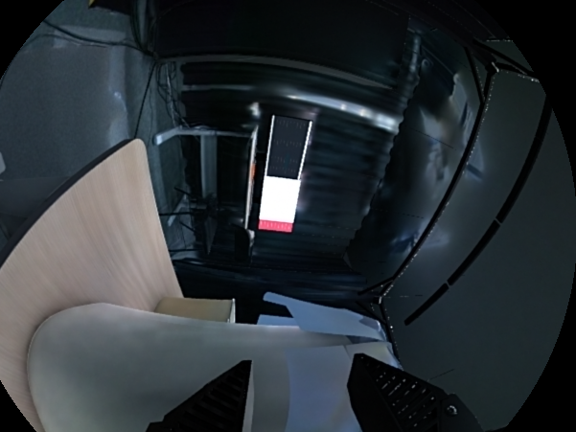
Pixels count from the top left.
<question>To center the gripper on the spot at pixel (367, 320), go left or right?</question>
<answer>Right for the spot at pixel (367, 320).</answer>
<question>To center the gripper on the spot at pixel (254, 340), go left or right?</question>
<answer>Left for the spot at pixel (254, 340).</answer>
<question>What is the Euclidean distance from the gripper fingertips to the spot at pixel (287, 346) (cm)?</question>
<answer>The gap is 3.9 cm.</answer>
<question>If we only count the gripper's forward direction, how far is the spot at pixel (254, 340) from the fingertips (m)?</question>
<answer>About 0.044 m.</answer>
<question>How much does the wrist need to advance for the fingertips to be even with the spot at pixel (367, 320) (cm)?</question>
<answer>Looks like 4.7 cm.</answer>
